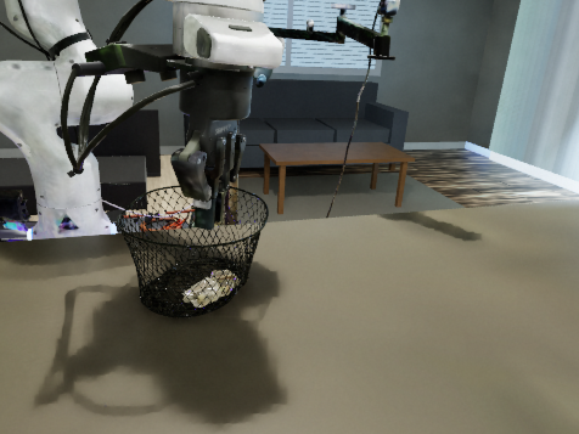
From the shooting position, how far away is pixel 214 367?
0.46 meters

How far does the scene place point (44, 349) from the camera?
46.7 cm

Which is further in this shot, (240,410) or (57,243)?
(57,243)

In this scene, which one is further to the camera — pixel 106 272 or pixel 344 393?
pixel 106 272

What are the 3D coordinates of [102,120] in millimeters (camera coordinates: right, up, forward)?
(-335, 172, 797)

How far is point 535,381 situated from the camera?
46.3cm

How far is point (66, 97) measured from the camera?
37.5 centimetres

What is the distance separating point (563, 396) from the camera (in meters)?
0.44

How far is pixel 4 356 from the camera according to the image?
45.4 cm

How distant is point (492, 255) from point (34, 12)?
2.722ft

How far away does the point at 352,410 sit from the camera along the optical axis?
41.4cm

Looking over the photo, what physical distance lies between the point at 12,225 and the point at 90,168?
235mm

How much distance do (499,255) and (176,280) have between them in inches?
20.14

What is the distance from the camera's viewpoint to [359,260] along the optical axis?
691 millimetres

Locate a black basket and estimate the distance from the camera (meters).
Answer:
[142, 298], 0.548 meters

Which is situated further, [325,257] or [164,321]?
[325,257]

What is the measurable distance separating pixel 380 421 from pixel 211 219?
10.38 inches

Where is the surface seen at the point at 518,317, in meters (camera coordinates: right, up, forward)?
(0.290, -0.128, 0.569)
